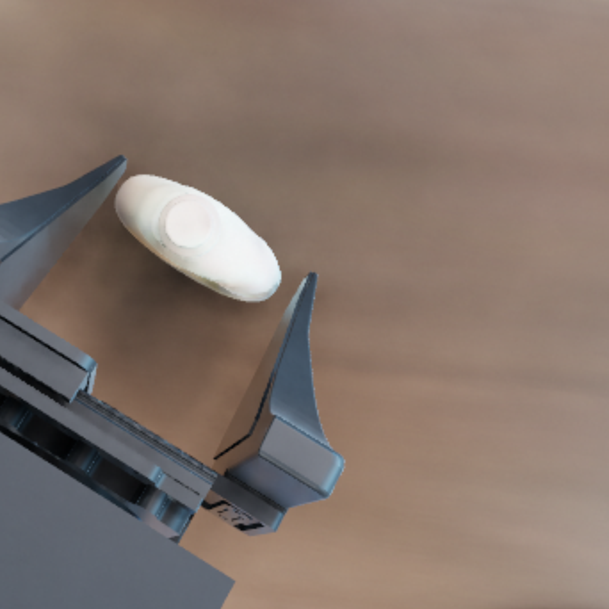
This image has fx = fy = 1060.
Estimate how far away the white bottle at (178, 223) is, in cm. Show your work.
Real size ≈ 6.2 cm
Edge pixels: (121, 185), (276, 288)
Apparent size = sqrt((276 - 121)^2 + (288 - 185)^2) = 186 px
Distance from the camera = focal length * real size / apparent size = 1060 * 6.2 / 186 = 35.3 cm
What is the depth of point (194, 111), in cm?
40.3
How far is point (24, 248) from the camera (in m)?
0.301
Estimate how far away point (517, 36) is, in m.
0.408
